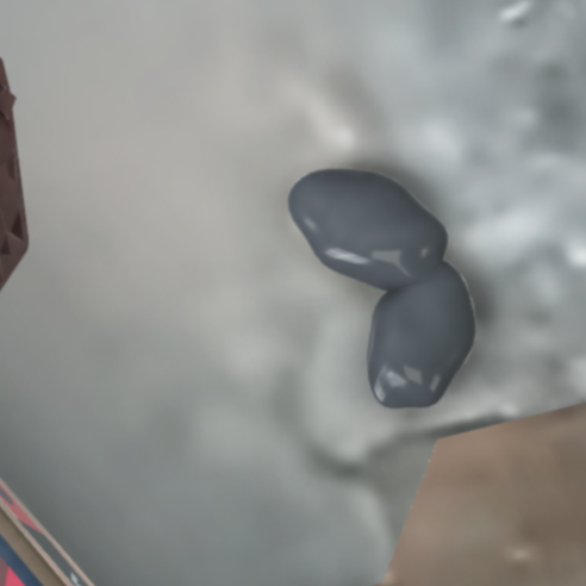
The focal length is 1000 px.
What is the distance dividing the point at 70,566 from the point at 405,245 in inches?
5.78

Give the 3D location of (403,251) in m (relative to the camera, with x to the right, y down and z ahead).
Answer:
(0.037, -0.014, 0.334)

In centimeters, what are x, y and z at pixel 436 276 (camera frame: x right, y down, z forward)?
(4.8, -0.5, 33.5)

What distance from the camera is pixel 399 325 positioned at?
33.0 centimetres

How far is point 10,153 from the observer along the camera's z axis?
0.095 metres

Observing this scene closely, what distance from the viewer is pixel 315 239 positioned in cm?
34.4

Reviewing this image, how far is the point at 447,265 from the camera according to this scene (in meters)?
0.338

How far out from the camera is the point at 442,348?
1.072 ft

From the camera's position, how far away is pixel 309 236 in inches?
13.62

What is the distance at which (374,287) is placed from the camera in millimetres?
342

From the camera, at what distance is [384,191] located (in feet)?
1.128

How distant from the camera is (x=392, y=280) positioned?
13.22 inches

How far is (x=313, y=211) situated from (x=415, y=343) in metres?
0.058

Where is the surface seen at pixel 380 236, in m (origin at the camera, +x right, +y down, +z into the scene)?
(0.029, -0.019, 0.335)
